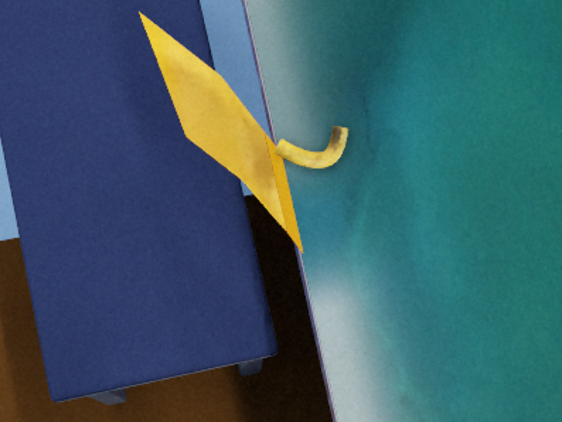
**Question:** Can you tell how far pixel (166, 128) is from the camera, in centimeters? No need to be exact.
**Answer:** 126

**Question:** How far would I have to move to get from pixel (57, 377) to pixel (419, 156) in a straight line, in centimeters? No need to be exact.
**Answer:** 48

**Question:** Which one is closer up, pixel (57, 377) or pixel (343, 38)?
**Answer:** pixel (343, 38)

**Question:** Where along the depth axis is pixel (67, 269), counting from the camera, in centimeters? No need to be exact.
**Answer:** 122

